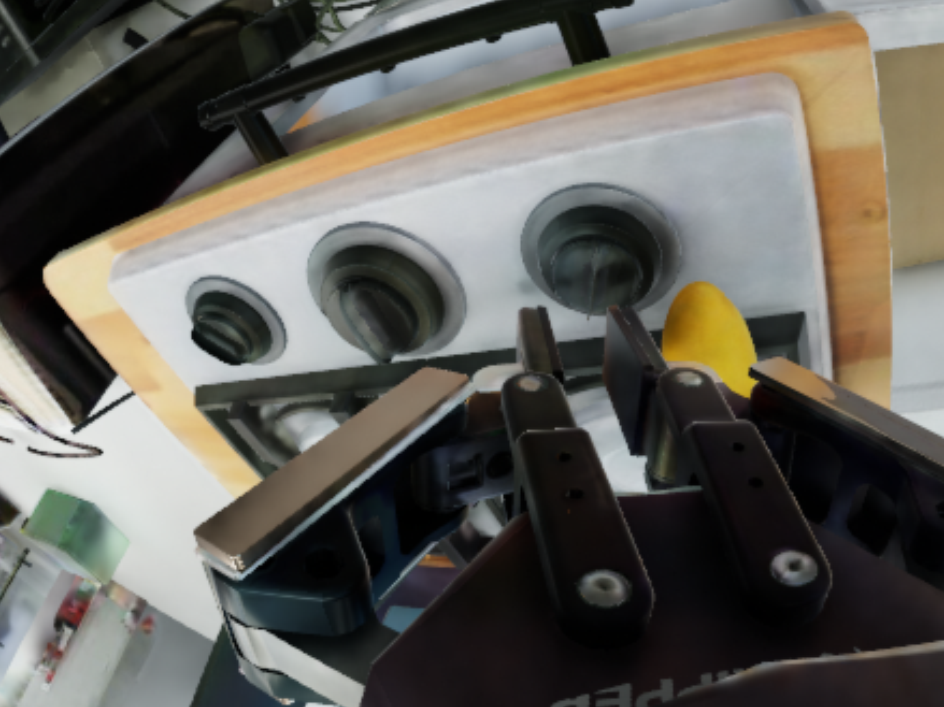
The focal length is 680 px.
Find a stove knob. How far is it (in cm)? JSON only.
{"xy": [585, 243], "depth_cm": 19.1}
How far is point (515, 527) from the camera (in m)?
0.098
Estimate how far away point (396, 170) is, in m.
0.217
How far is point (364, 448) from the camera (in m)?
0.103
